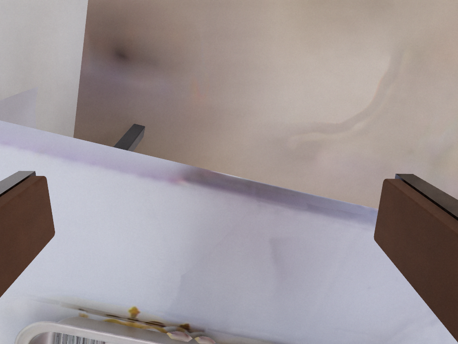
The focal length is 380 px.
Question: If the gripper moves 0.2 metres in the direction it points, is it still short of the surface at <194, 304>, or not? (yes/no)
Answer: yes

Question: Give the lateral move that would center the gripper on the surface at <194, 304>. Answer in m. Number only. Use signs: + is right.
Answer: -0.022

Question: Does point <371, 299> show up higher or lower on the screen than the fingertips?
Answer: lower

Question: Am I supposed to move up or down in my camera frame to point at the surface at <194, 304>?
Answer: down

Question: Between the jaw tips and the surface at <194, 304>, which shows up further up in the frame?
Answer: the jaw tips

